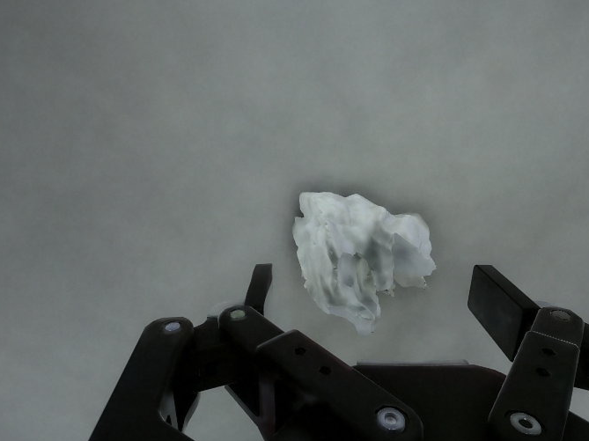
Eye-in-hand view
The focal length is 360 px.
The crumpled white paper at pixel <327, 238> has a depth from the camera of 13.3 cm.
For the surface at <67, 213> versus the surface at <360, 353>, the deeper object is the surface at <360, 353>.
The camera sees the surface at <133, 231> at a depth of 19.5 cm.
